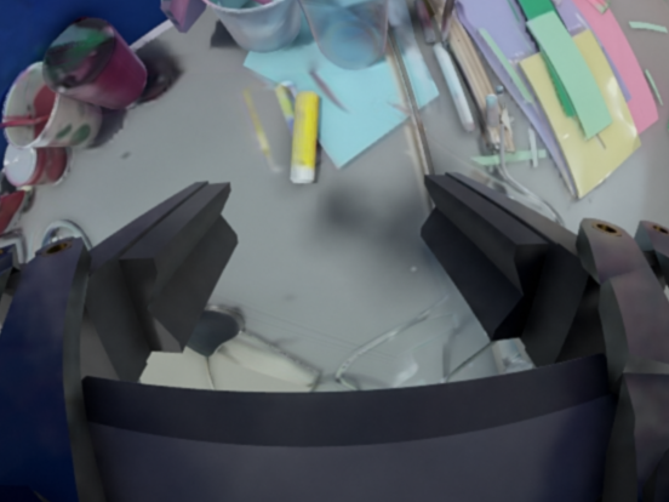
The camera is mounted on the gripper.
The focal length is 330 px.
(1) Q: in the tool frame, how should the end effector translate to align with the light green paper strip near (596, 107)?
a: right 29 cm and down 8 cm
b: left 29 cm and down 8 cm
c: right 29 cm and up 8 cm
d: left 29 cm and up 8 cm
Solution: c
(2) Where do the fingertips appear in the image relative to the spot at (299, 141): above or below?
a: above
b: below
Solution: b
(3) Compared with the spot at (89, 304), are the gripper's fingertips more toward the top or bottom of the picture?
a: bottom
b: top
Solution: b
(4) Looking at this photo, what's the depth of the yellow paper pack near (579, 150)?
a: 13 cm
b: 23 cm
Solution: b
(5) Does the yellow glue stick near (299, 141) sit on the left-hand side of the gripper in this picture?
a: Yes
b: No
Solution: a
